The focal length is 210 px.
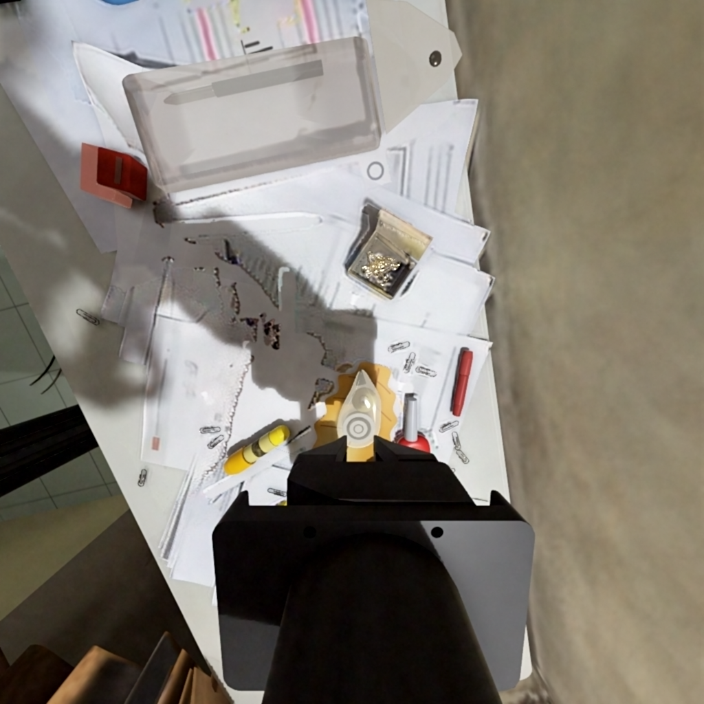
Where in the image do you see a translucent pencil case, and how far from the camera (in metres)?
[337,109], 0.160 metres

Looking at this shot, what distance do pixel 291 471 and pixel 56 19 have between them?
38.4 cm

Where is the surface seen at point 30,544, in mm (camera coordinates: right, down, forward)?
(-1292, 775, 836)

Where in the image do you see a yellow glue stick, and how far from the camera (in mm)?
[275,438], 206 mm

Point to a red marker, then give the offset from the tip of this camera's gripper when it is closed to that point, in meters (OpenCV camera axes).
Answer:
(460, 395), offset (0.102, -0.030, 0.039)

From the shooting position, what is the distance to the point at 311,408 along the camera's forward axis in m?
0.221

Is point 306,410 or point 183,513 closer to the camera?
point 306,410

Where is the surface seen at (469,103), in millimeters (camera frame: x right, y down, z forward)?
(94, -199, 167)

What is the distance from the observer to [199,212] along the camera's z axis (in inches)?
7.42

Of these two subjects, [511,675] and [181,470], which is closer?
[511,675]

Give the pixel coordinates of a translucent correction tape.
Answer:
(366, 423)

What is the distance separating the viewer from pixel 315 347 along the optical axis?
210 millimetres

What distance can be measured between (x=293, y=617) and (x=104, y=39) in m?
0.386

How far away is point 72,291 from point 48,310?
0.106ft

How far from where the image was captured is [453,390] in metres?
0.219

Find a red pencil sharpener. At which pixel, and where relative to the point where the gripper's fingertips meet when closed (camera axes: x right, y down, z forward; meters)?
(106, 166), offset (-0.204, -0.224, -0.002)

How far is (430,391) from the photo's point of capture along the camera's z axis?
8.60 inches

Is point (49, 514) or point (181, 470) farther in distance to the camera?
point (49, 514)

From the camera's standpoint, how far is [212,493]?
0.777 feet

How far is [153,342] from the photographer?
207mm

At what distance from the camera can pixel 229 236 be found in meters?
0.192

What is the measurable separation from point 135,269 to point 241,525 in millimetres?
252
